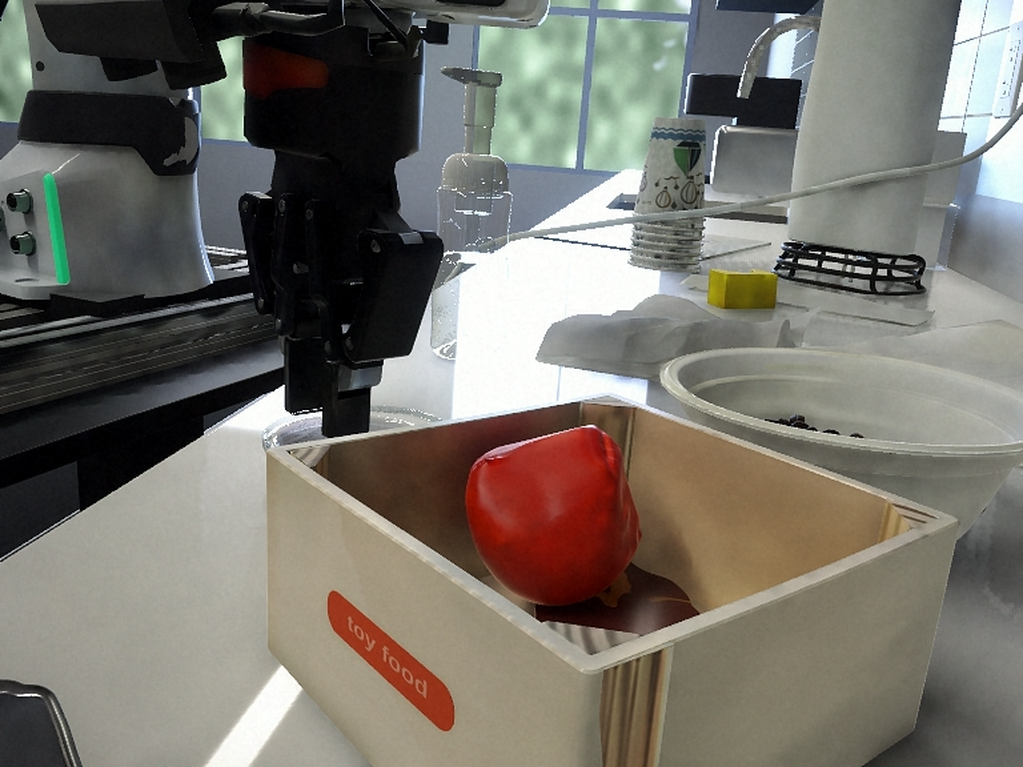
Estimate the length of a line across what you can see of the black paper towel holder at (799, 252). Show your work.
Physical size ~ 15.5 cm
Opposite edges: (777, 262), (921, 277)
Size in the image = sqrt((921 - 777)**2 + (277 - 262)**2) = 145 px
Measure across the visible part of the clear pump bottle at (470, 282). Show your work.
Physical size ~ 10.6 cm
Opposite edges: (466, 359), (476, 194)
Size in the image = sqrt((476 - 466)**2 + (359 - 194)**2) = 165 px
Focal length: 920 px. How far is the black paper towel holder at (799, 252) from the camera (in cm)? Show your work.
Depth = focal length * physical size / size in the image = 920 * 15.5 / 145 = 98.3 cm
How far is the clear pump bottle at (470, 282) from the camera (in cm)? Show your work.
Depth = focal length * physical size / size in the image = 920 * 10.6 / 165 = 59.1 cm
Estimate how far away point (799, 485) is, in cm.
26.9
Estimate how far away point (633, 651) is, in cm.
16.6
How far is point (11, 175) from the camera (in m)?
0.675
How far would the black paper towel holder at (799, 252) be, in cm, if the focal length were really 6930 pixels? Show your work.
Depth = focal length * physical size / size in the image = 6930 * 15.5 / 145 = 740.8 cm
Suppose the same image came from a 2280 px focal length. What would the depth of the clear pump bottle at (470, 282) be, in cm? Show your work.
Depth = focal length * physical size / size in the image = 2280 * 10.6 / 165 = 146.5 cm
